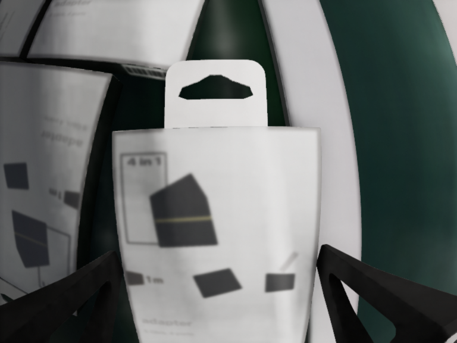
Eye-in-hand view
which closer to fingertip, the point at 197,111 or the point at 76,92 The point at 197,111.
Is the point at 63,113 found on the right side of the jaws from the camera's view? Return a boolean. False
How far should the end effector advance along its axis to be level with the point at 63,113? 0.020 m.
